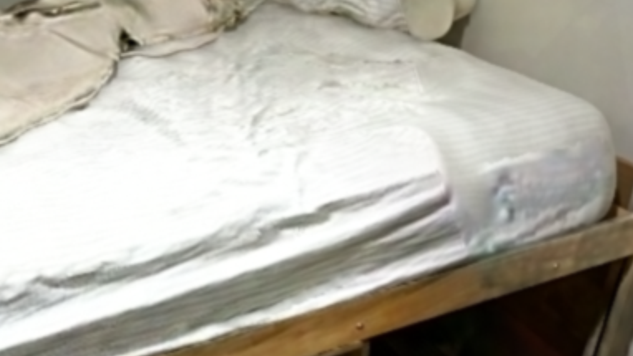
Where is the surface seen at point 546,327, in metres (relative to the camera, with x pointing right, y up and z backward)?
(0.642, -0.427, -2.135)

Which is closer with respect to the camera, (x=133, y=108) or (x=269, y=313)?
(x=269, y=313)

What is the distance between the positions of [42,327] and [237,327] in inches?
14.20

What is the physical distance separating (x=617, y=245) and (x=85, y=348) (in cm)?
124.4

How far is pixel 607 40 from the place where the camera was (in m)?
1.838

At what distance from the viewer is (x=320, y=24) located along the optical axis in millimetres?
2074

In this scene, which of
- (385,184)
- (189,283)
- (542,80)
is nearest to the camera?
(189,283)

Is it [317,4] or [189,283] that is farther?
[317,4]

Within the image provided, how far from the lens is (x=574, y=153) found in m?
1.589

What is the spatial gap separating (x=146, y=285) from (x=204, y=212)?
0.528 ft

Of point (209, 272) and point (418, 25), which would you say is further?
point (418, 25)

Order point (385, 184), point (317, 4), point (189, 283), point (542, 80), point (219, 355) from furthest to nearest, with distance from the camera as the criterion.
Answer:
1. point (317, 4)
2. point (542, 80)
3. point (385, 184)
4. point (219, 355)
5. point (189, 283)

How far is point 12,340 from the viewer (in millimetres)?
972

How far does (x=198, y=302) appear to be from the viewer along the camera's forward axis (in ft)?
3.735

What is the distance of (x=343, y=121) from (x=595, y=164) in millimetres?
558

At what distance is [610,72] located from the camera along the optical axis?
1.849 meters

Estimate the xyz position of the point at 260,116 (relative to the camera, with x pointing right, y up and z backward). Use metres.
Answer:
(-0.124, 0.134, -1.499)

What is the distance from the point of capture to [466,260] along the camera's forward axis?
147.0 centimetres

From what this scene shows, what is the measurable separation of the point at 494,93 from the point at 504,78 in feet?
0.382

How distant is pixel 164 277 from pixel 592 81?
129.2 centimetres

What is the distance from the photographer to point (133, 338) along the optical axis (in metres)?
1.105

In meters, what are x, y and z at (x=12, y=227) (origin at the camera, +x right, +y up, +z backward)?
(-0.491, -0.081, -1.049)

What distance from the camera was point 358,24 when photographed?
222.7cm
